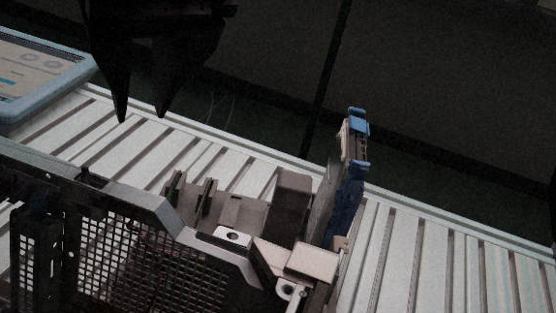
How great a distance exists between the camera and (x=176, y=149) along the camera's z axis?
73.0 cm

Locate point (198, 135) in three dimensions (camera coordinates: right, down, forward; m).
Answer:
(-0.109, -0.030, 0.771)

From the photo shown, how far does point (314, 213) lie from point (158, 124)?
0.977ft

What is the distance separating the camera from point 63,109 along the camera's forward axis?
748mm

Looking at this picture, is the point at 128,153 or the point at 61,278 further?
the point at 128,153

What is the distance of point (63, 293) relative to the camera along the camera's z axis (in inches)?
17.34

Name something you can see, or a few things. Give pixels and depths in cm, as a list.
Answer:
- hard drive (346, 159): 49.4 cm

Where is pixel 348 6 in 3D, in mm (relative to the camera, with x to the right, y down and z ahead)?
(156, -333, 1195)

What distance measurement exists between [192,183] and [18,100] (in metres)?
0.22

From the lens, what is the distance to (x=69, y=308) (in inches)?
17.11

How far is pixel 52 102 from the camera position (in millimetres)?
735

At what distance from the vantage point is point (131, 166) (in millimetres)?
697

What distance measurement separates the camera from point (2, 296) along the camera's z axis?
0.47 m

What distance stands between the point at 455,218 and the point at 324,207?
0.29 metres

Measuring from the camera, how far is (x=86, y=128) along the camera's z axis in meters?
0.72
